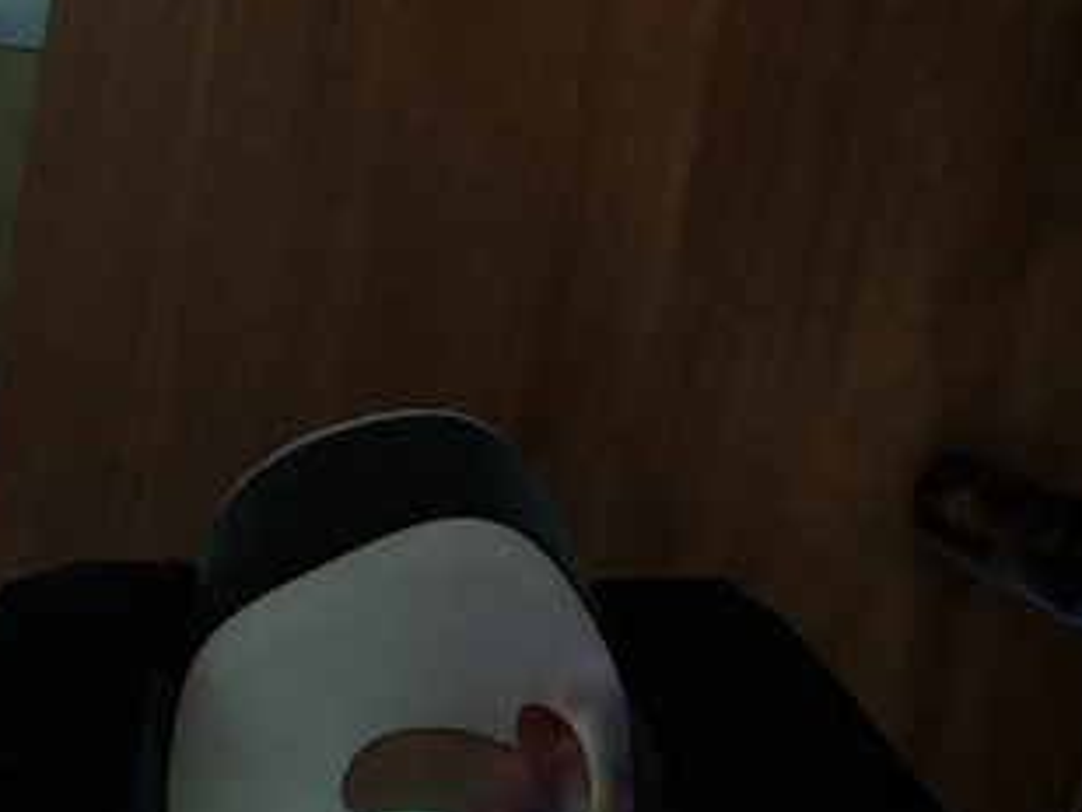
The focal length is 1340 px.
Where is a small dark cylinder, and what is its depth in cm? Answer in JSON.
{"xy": [1062, 575], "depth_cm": 18.4}
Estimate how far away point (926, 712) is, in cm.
23.6
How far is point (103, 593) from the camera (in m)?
0.100
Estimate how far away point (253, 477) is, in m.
0.120
